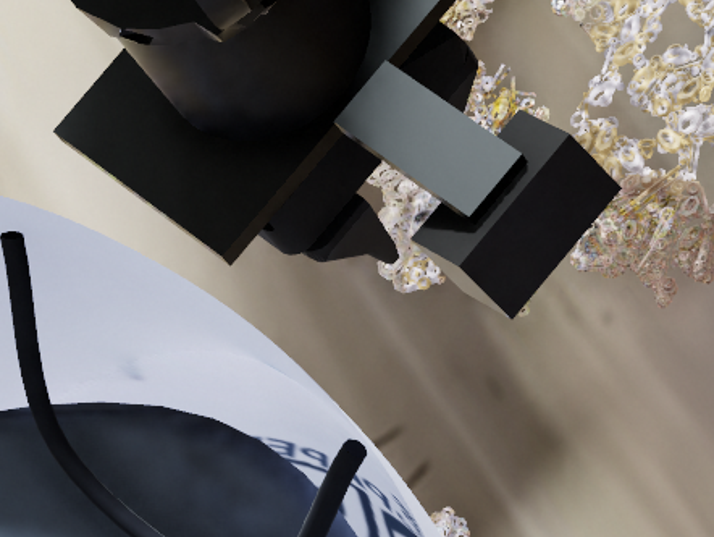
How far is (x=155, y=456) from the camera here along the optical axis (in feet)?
3.154

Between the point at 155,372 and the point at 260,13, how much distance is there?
15.6 cm

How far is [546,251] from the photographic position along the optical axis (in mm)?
1132

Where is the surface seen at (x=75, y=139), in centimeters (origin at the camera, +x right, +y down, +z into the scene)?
(-7.2, -3.3, 119.3)

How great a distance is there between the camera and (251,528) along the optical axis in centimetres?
94.7

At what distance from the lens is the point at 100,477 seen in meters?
0.964

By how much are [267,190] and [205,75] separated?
39 mm

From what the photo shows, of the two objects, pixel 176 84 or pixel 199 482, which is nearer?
pixel 199 482

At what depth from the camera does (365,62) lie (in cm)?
117.2

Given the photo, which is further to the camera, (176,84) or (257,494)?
(176,84)

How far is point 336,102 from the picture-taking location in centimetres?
117.0

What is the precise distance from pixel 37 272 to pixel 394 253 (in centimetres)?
31.0

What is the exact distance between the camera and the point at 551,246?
44.60 inches

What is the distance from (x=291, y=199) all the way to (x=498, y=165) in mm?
68

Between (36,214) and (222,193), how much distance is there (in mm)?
247

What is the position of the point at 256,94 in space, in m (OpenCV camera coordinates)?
(-0.025, -0.043, 1.153)

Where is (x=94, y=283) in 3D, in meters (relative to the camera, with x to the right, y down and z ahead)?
(-0.053, 0.003, 0.949)

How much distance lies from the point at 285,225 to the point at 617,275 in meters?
0.120

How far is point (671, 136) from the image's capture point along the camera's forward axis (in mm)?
1264

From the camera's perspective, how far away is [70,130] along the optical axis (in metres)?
1.195
